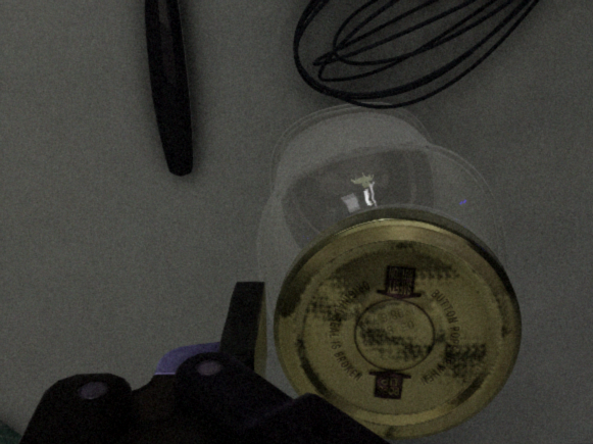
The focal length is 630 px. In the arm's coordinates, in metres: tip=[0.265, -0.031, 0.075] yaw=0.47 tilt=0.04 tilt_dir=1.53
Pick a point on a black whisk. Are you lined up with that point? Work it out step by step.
Black whisk: at (432, 45)
Spot straight below the gripper: (366, 165)
Gap right in the picture ≈ 0.022 m
Gap up in the picture ≈ 0.061 m
Picture right, in the arm's axes = (cos(yaw), sin(yaw)) = (cos(0.47), sin(0.47)) = (0.892, 0.453)
Picture up, in the arm's axes = (-sin(yaw), cos(yaw)) = (-0.453, 0.892)
Move = gap right · picture right + gap up · picture up = 0.022 · (0.892, 0.453) + 0.061 · (-0.453, 0.892) = (-0.008, 0.064) m
Target = tip + move = (0.265, -0.031) + (-0.008, 0.064) = (0.257, 0.033) m
Length of the move = √((-0.008)² + 0.064²) = 0.064 m
Lined up (within 0.02 m)? 0.064 ≥ 0.02, so no
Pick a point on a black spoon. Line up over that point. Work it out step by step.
Black spoon: at (175, 109)
Spot straight below the gripper: (366, 165)
Gap right in the picture ≈ -0.095 m
Gap up in the picture ≈ 0.029 m
Picture right, in the arm's axes = (cos(yaw), sin(yaw)) = (cos(0.47), sin(0.47)) = (0.892, 0.453)
Picture up, in the arm's axes = (-sin(yaw), cos(yaw)) = (-0.453, 0.892)
Move = gap right · picture right + gap up · picture up = -0.095 · (0.892, 0.453) + 0.029 · (-0.453, 0.892) = (-0.098, -0.017) m
Target = tip + move = (0.265, -0.031) + (-0.098, -0.017) = (0.167, -0.048) m
Length of the move = √((-0.098)² + (-0.017)²) = 0.099 m
Lined up already (within 0.02 m)? 0.099 ≥ 0.02, so no
